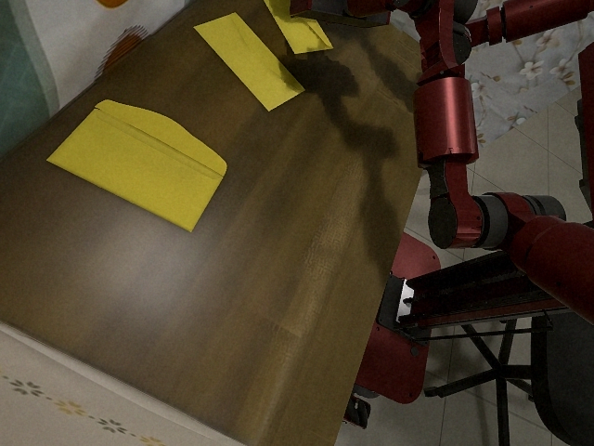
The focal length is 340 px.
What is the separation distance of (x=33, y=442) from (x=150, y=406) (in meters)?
0.187

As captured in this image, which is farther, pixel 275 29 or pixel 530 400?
pixel 530 400

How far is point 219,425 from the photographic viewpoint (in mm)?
449

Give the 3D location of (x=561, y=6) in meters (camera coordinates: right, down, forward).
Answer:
(0.462, -0.376, 0.597)

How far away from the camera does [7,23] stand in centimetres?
37.7

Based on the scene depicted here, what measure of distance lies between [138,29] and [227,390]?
602 mm

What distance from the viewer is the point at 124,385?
16.75 inches

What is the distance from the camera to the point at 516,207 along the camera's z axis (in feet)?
1.305

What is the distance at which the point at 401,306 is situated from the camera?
1.043 meters

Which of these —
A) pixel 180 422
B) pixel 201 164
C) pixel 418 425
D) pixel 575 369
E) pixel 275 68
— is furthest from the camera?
pixel 418 425

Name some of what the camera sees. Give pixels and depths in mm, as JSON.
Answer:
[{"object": "yellow envelope", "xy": [251, 54], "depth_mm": 694}]

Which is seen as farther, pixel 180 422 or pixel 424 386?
pixel 424 386

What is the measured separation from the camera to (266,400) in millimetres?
481

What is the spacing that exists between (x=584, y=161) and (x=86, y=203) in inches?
25.55

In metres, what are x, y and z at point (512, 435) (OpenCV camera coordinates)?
(0.932, 0.916, 1.481)

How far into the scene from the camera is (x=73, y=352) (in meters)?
0.420

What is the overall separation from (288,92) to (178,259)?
401mm

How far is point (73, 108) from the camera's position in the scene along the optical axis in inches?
20.73
